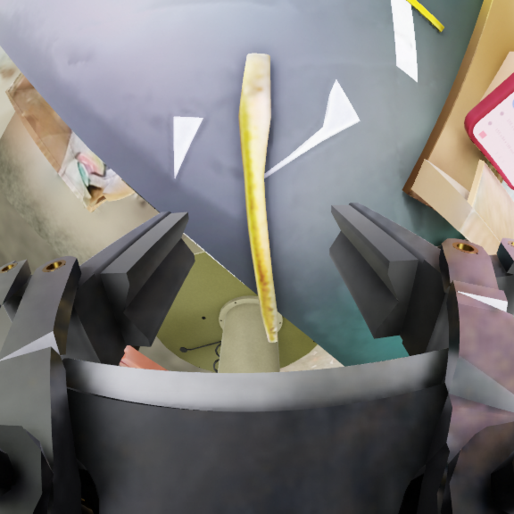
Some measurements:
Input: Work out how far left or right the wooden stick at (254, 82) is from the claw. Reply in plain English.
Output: 0.003 m to the left.
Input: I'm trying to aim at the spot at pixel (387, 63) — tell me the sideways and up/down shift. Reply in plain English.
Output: Shift 0.073 m to the right and 0.091 m up.
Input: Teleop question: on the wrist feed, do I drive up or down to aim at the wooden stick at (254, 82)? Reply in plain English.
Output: Go up.
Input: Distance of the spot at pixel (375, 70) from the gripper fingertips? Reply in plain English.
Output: That's about 0.116 m.
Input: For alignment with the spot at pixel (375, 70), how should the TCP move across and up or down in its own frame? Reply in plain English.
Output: To line the gripper up with the spot at pixel (375, 70) in its own frame, it should move 0.065 m to the right and 0.085 m up.
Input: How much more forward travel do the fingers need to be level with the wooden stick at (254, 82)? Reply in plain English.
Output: The wooden stick at (254, 82): 0.037 m.
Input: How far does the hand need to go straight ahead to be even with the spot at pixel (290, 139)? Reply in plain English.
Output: 0.051 m forward.
